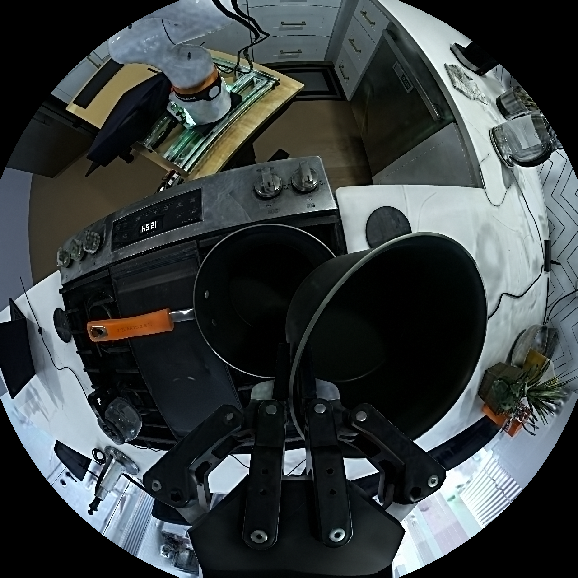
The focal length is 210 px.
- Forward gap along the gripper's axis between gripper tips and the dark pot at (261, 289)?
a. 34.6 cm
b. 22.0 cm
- b.
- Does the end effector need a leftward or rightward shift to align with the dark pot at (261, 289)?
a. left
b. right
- a.
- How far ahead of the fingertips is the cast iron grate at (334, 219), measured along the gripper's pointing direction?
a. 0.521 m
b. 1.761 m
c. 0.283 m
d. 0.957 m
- c.
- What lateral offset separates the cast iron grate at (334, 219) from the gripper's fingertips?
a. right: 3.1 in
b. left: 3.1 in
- a.
